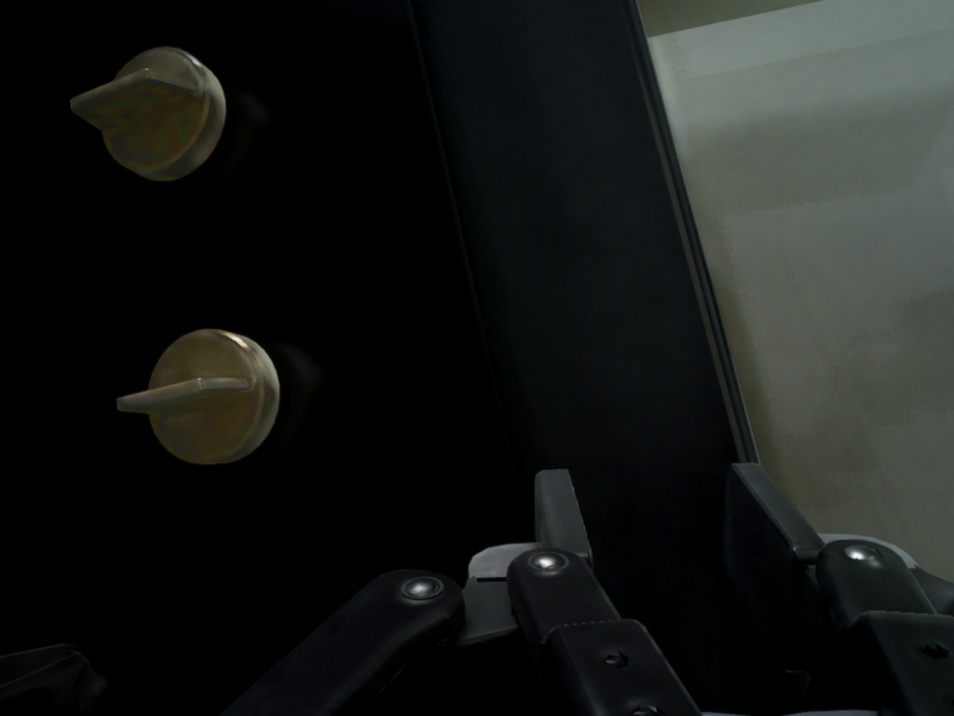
Query: The gripper must shift which way to line up with the knob at column 223, row 421, left or right?
Result: left
Query: How far to go forward till I'm level with the knob at column 223, row 421 (inches)?
Result: 3.3
Query: Measure the sideways offset of the spot at pixel column 162, row 171 from the jaws. Answer in inches.
Result: left 5.2
